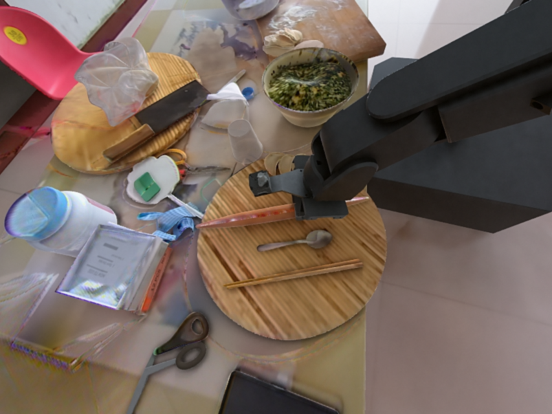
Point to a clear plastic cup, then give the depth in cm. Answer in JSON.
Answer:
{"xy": [241, 148], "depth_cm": 46.5}

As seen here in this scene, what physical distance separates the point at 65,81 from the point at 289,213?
1.350 m

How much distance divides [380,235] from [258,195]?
24.2 centimetres

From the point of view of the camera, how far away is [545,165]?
663 mm

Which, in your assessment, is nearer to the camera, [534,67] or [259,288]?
[534,67]

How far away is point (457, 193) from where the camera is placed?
2.172 feet

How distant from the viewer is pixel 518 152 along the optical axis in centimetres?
69.0

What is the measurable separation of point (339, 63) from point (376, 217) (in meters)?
0.364

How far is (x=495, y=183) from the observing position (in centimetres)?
65.9

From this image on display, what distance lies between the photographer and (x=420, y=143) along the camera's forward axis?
0.215 meters

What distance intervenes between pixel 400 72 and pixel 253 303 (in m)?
0.356

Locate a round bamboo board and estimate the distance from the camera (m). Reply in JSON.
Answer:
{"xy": [320, 304], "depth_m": 0.357}

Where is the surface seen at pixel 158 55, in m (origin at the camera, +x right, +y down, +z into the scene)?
(-0.365, -0.472, 0.686)

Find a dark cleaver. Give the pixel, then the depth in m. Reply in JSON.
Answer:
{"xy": [151, 118], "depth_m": 0.559}

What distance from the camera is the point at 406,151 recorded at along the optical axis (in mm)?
224

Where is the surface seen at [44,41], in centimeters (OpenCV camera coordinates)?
(-104.1, -74.3, 98.6)

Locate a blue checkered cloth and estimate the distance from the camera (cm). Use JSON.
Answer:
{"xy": [165, 220], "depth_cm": 43.6}

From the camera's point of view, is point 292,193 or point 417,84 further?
point 292,193

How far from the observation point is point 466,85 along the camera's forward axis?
0.155 meters

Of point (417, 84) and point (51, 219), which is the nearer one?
point (417, 84)

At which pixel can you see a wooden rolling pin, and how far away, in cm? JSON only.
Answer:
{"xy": [252, 216], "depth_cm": 39.2}

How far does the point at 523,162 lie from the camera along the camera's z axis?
67.5 cm
